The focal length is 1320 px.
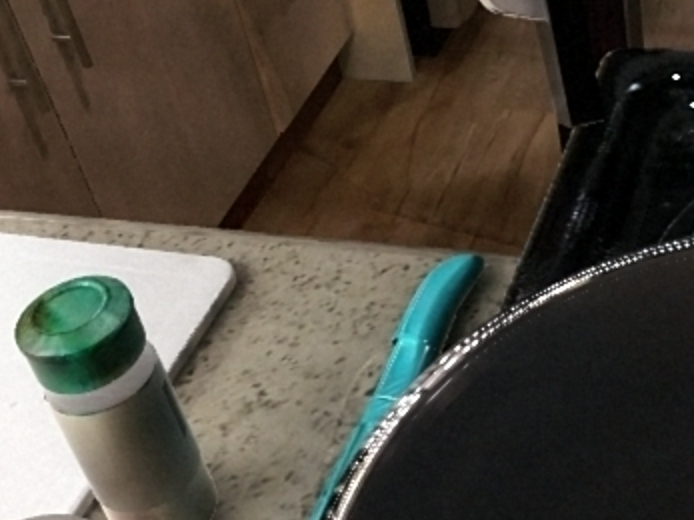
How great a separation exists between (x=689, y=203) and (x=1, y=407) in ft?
1.02

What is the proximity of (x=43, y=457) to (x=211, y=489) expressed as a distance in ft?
0.27

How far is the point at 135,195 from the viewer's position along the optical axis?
1764mm

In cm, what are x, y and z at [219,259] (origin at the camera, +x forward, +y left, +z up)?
(66.1, 5.9, 0.1)

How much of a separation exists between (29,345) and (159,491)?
80 mm

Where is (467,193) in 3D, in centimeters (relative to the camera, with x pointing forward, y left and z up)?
(204.0, -18.5, 10.3)

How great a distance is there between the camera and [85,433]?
0.49m

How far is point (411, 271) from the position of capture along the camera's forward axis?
637 millimetres

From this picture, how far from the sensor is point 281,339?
621 mm

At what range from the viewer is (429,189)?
206.8cm

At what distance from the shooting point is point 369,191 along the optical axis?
2.10 meters

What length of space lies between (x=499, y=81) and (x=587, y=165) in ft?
5.61

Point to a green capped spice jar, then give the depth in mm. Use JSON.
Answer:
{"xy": [127, 419], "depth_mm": 494}

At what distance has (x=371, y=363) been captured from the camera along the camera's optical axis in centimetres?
59.6

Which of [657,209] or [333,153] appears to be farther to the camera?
[333,153]

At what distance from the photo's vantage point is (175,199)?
72.76 inches
